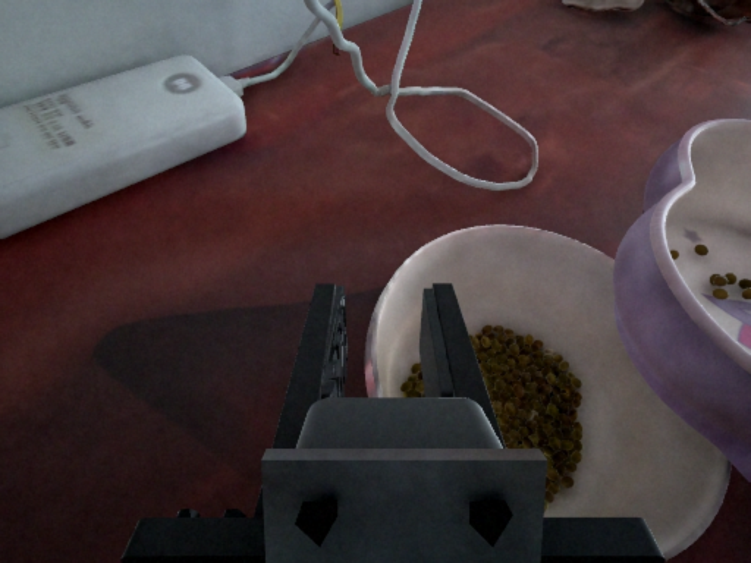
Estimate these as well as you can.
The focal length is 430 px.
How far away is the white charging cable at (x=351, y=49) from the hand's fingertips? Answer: 4.2 inches
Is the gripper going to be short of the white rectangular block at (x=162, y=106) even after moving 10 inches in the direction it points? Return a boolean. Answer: False
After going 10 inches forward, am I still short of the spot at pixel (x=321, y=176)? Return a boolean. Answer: False
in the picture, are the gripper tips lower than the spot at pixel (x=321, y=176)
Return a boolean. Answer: True
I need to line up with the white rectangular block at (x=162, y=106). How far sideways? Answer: 4.8 inches to the left
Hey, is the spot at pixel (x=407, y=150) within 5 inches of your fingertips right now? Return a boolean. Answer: False
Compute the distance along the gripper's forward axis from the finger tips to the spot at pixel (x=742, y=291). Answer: 0.5 inches
